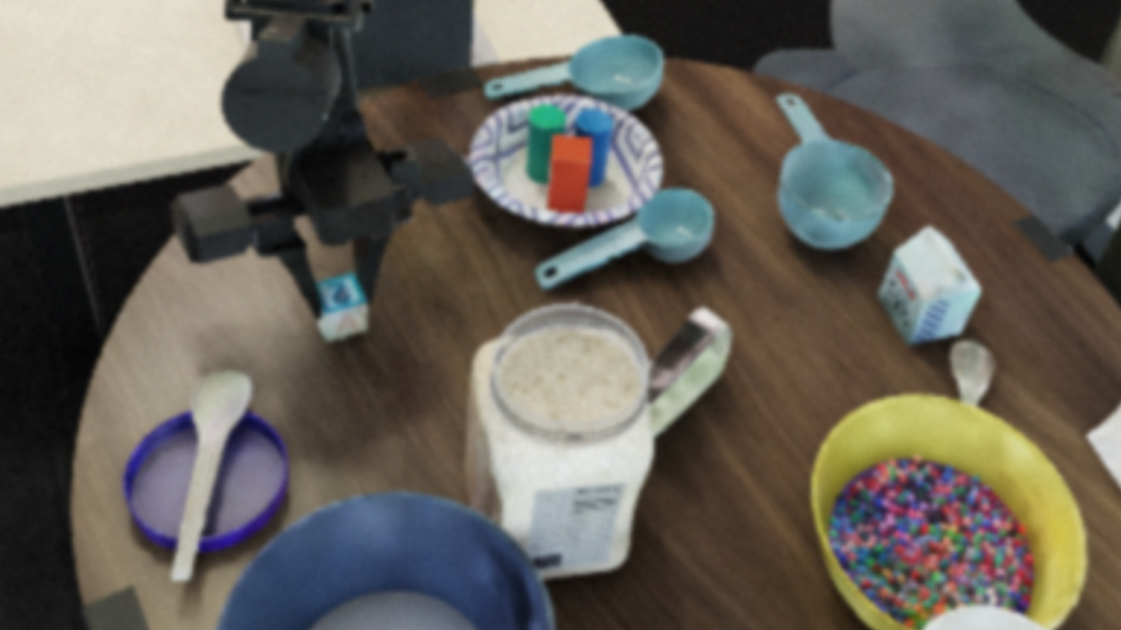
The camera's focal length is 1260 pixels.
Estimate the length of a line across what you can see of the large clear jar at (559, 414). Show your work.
Actual span ≈ 16.5 cm
Edge pixels: (559, 306), (559, 576)
Span in pixels = 576 − 306 = 270 px
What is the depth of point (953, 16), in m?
2.385
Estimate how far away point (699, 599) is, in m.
0.780
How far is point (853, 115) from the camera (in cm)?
114.9
